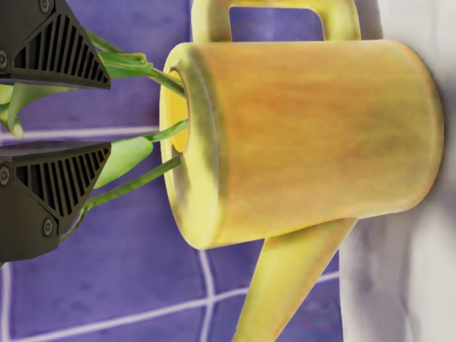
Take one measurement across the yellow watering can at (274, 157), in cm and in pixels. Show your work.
Actual size: about 12.3 cm
Edge pixels: (168, 54), (350, 230)
Apparent size = sqrt((350 - 168)^2 + (230 - 54)^2) = 253 px
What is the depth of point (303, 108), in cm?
23.8
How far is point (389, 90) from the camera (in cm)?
25.8
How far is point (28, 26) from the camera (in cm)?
14.8
